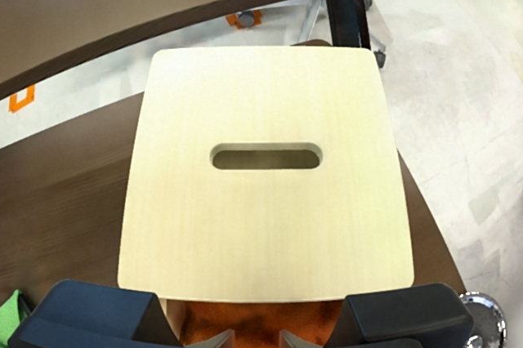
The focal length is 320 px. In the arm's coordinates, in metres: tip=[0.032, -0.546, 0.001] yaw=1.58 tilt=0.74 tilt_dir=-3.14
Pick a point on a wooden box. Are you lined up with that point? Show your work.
Wooden box: pixel (266, 138)
Going straight down, the gripper lands at: (257, 329)
Offset right in the image ≈ 0.004 m
Offset up in the image ≈ 0.102 m
Image right, in the arm's axes = (cos(yaw), sin(yaw)) = (cos(1.58), sin(1.58)) = (-0.009, 1.000)
Image up, in the arm's axes = (-sin(yaw), cos(yaw)) = (-1.000, -0.009)
Move = offset right * image right + offset up * image up = 0.004 * (-0.009, 1.000) + 0.102 * (-1.000, -0.009) = (-0.102, 0.003) m
Target = tip + move = (0.032, -0.546) + (-0.102, 0.003) = (-0.070, -0.543) m
Distance to move = sqrt((-0.102)^2 + 0.003^2) = 0.102 m
Lined up (within 0.02 m)? 0.102 >= 0.02, so no
